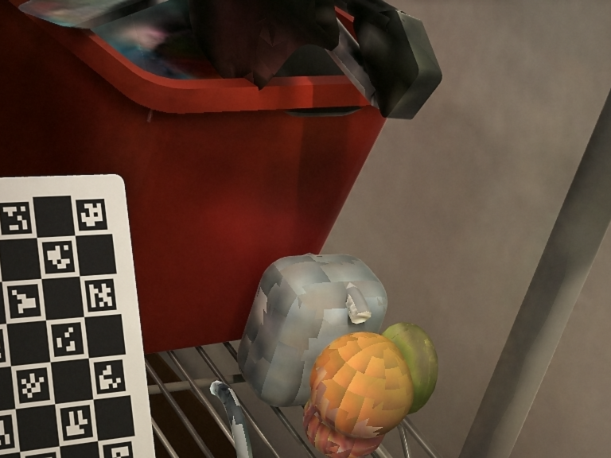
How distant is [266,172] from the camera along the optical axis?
0.868m

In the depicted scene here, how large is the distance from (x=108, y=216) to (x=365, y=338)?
0.161 m

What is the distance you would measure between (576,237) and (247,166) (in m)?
0.185

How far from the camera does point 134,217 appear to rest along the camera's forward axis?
836 millimetres

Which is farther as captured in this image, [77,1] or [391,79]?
[77,1]

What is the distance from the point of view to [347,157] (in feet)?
2.940

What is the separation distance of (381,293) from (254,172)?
103 millimetres

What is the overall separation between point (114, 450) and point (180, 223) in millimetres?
147

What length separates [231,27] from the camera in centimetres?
81.4

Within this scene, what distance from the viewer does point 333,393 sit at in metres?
0.839

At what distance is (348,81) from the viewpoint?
2.780 feet

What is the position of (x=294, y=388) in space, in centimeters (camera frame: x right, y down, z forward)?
(-0.6, 9.0, 89.4)

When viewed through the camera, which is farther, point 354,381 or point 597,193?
point 354,381

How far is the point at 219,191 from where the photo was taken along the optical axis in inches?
33.76

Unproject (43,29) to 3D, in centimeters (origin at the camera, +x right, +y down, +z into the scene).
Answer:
(-13.6, -10.4, 82.8)

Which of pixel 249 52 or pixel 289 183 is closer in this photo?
pixel 249 52

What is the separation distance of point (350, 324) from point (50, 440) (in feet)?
0.672

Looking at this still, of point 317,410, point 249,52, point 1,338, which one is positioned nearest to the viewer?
point 1,338

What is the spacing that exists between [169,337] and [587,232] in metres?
0.266

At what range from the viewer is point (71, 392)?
755 mm

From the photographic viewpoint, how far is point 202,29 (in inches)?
33.34

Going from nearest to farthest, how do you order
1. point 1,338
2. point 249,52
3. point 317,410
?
point 1,338 → point 249,52 → point 317,410

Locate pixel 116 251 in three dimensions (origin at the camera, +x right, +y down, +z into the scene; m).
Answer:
(-0.093, 0.011, 0.779)
